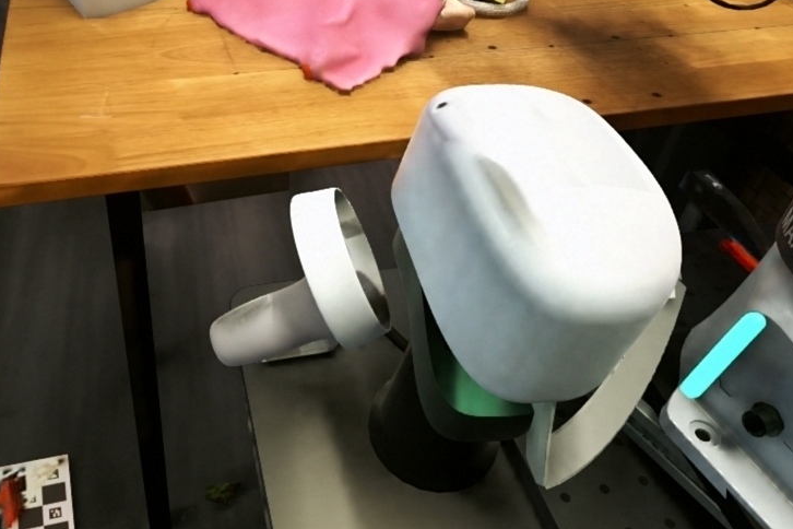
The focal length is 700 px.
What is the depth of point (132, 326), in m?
0.74
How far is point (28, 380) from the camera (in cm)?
144.3
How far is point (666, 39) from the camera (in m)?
0.82
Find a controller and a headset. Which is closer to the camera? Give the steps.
Controller: at (270, 320), depth ≈ 41.4 cm
Headset: at (532, 225), depth ≈ 28.6 cm
Depths: 28.6 < 41.4
Answer: headset
